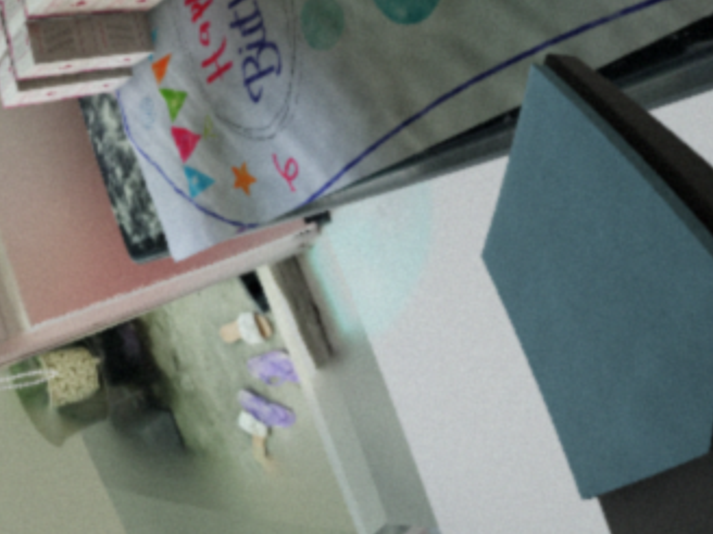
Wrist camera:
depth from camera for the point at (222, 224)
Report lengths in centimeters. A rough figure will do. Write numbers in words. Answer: seventy-nine centimetres
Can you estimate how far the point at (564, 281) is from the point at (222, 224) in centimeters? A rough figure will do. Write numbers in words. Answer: seventy-six centimetres
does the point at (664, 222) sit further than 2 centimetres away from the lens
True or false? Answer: true
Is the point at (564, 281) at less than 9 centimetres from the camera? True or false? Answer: true
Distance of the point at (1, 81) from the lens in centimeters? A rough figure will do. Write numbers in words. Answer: seventy-one centimetres
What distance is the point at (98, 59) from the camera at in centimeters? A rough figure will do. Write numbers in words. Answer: seventy-one centimetres
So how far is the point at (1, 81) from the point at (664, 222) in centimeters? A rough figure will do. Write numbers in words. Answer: eighty-seven centimetres
